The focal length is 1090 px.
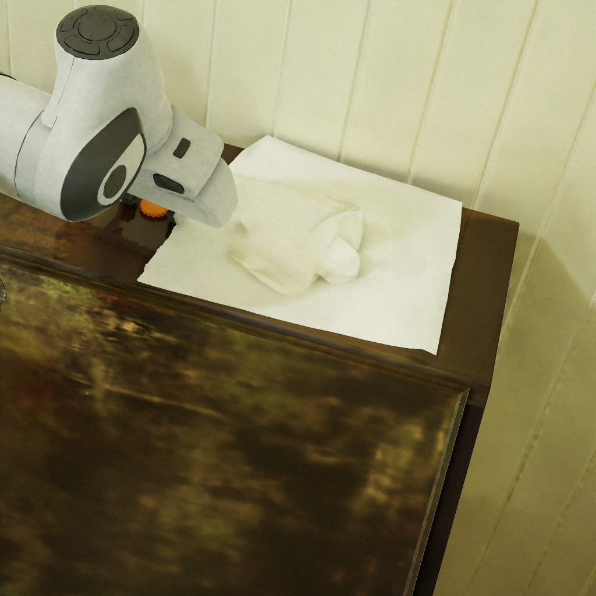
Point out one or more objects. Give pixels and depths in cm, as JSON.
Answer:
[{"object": "crumpled white sheet", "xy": [321, 227], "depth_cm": 114.0}]

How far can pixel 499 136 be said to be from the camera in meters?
1.215

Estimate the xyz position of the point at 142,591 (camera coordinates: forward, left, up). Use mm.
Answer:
(1066, 152, -287)

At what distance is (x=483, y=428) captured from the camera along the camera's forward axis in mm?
1523

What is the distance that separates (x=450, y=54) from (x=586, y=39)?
0.464 feet

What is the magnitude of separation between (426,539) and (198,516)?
22.3 centimetres

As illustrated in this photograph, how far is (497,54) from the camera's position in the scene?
1.150 metres

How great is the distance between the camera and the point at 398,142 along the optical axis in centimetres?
125.2

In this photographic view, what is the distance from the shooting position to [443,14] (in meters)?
1.136

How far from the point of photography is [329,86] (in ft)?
4.024

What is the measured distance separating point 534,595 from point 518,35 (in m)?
0.979

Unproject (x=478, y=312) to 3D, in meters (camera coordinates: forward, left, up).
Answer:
(1.130, -0.187, -0.015)

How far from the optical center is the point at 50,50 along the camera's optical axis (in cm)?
128.9

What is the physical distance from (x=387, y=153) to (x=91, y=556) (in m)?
0.558

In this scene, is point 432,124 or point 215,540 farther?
point 432,124

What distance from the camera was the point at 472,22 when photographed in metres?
1.134

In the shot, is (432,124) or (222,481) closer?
(222,481)

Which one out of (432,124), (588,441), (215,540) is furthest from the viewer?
(588,441)
